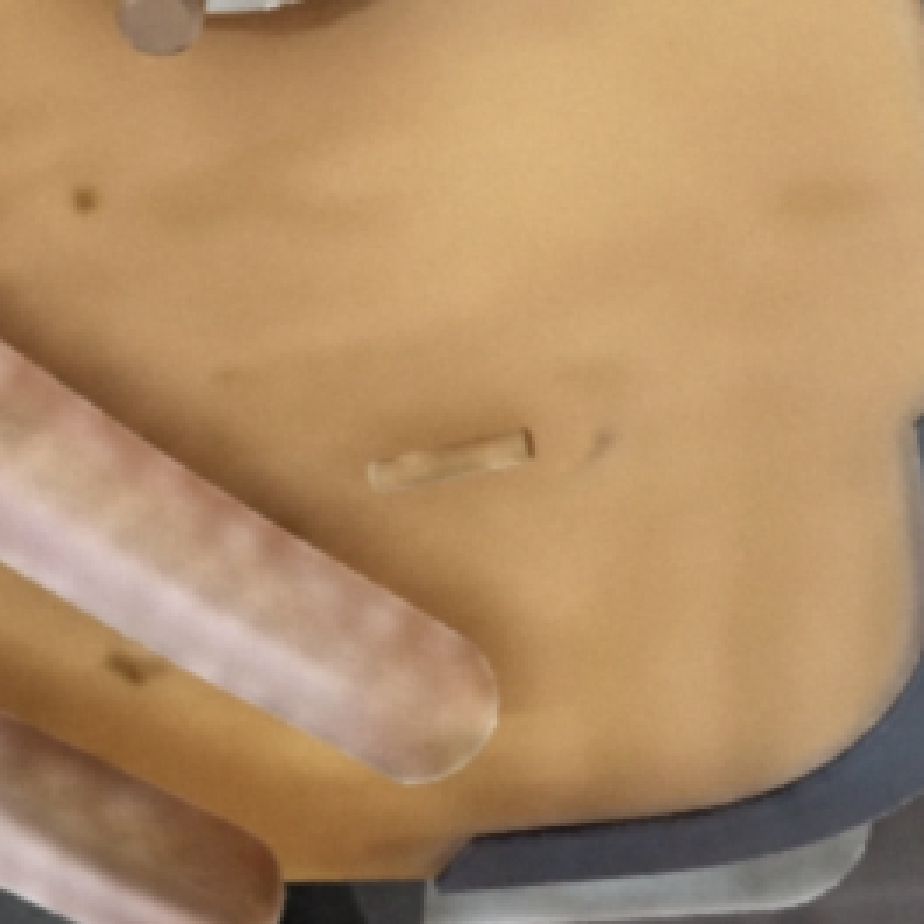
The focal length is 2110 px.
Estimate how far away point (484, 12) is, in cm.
17.1
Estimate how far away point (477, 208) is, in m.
0.186
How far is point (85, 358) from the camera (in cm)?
20.6
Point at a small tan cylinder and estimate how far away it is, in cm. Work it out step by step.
Pixel: (428, 470)
Edge pixels: (369, 479), (535, 442)
Apparent size = sqrt((535 - 369)^2 + (479 - 442)^2) = 170 px
Actual size: about 1.7 cm
Distance from the camera = focal length * actual size / apparent size = 2110 * 1.7 / 170 = 21.1 cm
